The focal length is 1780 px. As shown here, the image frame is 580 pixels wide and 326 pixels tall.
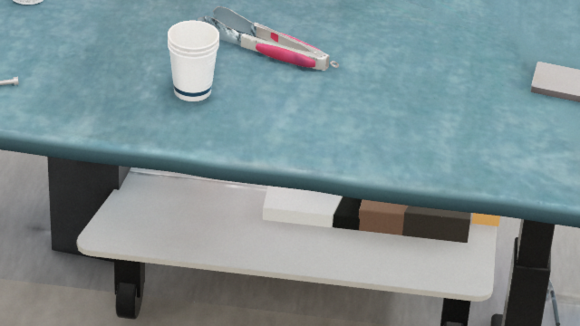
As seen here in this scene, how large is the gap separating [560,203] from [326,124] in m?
0.350

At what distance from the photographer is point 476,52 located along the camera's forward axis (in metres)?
2.658

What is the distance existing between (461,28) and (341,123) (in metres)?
0.323

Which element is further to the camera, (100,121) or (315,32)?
(315,32)

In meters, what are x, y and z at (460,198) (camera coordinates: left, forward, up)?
(-0.229, 2.379, -0.048)

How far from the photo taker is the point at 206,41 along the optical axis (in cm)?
252.4

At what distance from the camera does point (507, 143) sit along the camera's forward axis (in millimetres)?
2476

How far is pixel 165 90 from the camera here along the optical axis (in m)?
2.544

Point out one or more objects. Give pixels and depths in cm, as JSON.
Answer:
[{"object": "flat box", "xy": [545, 85], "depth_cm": 257.5}, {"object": "cup", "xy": [202, 54], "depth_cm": 247.1}]

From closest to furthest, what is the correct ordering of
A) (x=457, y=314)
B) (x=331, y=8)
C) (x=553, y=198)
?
(x=553, y=198), (x=331, y=8), (x=457, y=314)

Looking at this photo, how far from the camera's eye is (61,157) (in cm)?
244.7

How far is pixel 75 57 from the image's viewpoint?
260.1cm

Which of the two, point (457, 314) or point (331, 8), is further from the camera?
point (457, 314)

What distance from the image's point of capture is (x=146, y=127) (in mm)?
2469

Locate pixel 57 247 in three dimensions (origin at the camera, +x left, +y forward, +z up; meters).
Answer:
(0.452, 3.460, -0.165)

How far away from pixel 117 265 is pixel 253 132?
0.843 meters

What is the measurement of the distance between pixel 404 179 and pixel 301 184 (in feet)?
0.459

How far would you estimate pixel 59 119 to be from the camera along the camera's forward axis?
8.122ft
